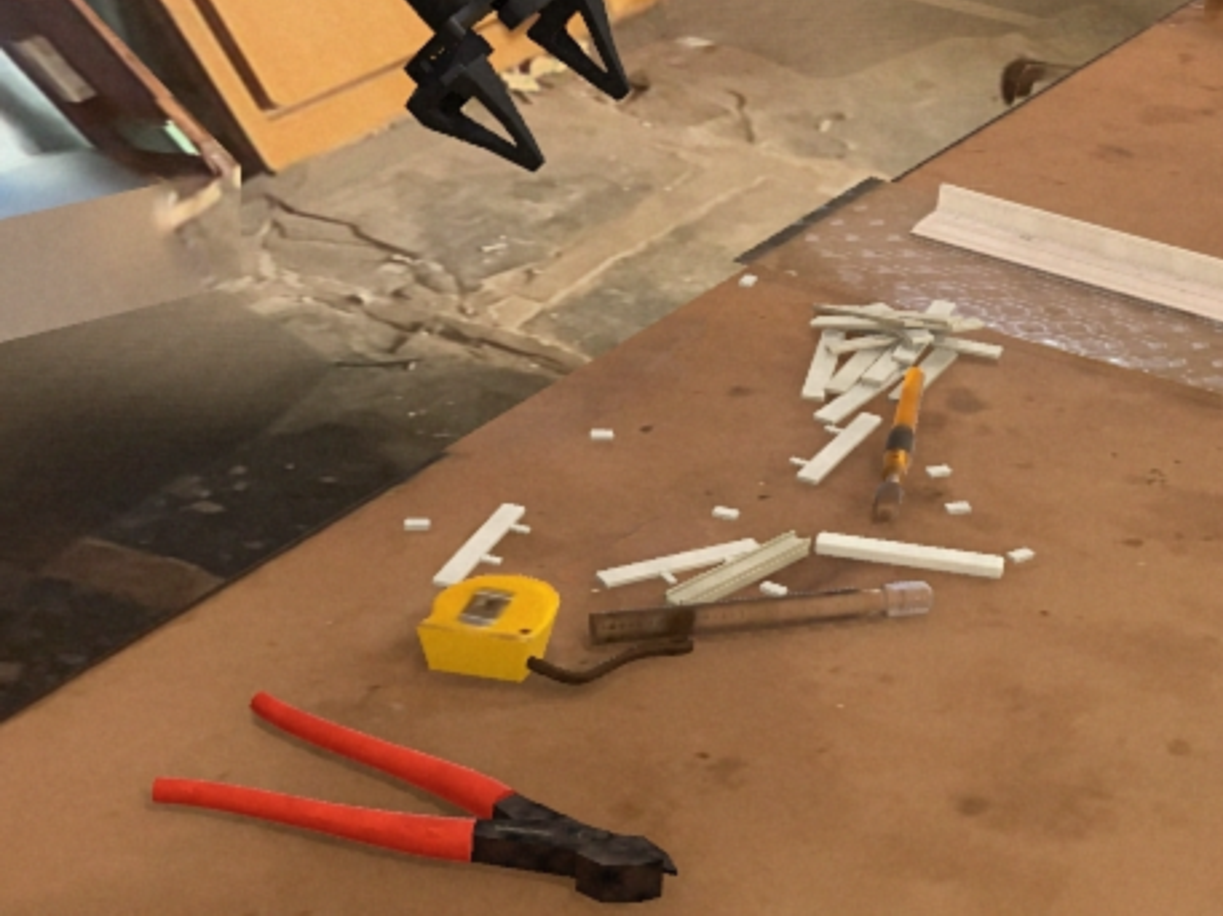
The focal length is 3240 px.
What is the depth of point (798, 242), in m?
1.931
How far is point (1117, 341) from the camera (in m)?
1.831
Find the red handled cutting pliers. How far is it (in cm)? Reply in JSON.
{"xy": [598, 855], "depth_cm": 129.7}
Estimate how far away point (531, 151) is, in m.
1.966
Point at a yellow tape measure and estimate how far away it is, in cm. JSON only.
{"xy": [493, 609], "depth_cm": 145.7}
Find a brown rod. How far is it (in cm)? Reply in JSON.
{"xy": [868, 603], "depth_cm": 151.9}
